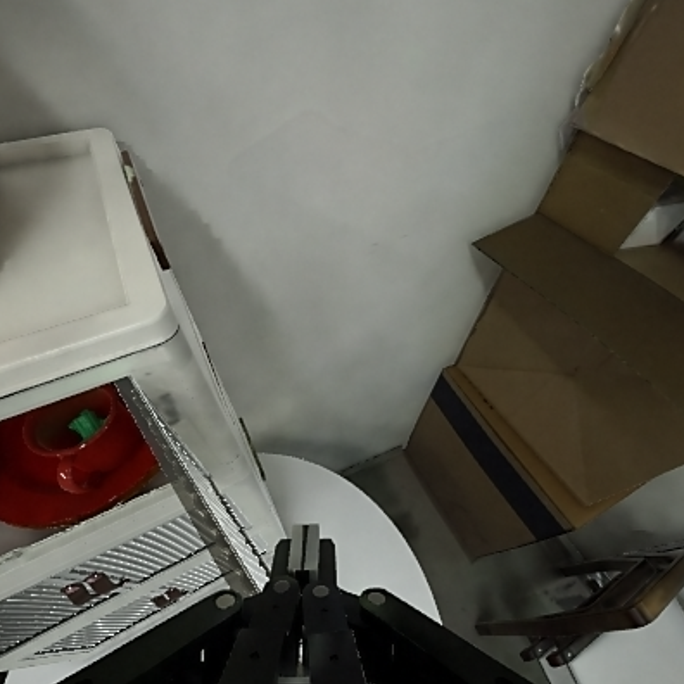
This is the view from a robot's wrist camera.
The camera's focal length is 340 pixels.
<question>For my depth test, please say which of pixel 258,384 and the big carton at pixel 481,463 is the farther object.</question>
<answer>The big carton at pixel 481,463 is deeper.</answer>
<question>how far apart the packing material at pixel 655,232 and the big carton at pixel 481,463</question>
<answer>Estimated: 77.9 centimetres.</answer>
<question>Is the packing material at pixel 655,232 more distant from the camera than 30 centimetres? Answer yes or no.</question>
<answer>Yes</answer>
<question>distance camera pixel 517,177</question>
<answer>71.1 centimetres.</answer>
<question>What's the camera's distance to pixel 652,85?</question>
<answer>Approximately 52.9 centimetres.</answer>
